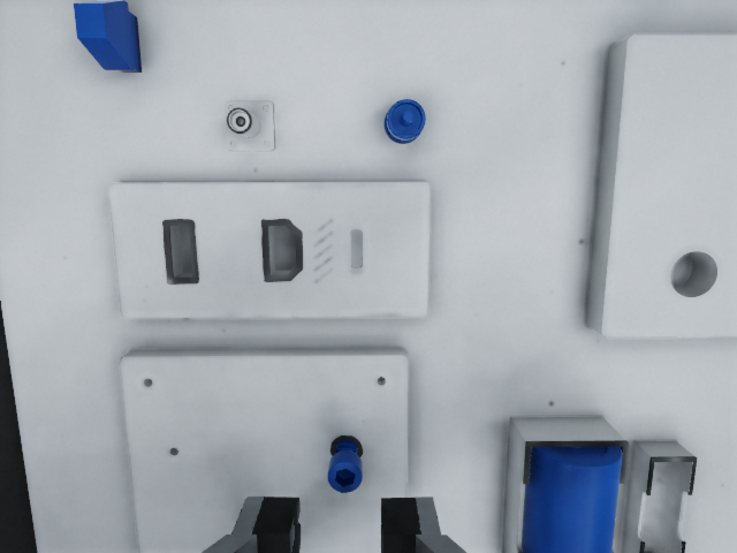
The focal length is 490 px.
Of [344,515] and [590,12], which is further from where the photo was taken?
[344,515]

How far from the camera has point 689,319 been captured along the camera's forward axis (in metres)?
0.181

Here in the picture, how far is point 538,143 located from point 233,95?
11.4cm

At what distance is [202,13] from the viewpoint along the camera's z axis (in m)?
0.173

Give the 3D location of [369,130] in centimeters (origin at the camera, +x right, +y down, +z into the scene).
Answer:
(0.0, -5.4, 18.1)

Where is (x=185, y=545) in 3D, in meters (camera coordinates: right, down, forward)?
(-0.076, 0.111, 0.202)

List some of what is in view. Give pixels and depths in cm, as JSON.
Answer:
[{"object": "small blue peg", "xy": [349, 470], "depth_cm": 18.1}, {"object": "large blue battery cylinder", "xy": [561, 513], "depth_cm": 17.6}, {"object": "small blue block", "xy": [106, 35], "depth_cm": 15.0}]

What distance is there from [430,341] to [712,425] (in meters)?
0.124

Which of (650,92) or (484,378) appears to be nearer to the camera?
(650,92)

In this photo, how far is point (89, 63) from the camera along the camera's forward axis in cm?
17.6

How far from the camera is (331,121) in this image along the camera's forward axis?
0.180 meters

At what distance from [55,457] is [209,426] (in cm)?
7.1

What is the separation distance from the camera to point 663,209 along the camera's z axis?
0.173 meters

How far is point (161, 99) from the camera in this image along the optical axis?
17.8 centimetres

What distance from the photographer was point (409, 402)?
201mm

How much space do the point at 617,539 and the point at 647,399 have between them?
66mm

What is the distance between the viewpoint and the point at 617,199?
6.79 inches
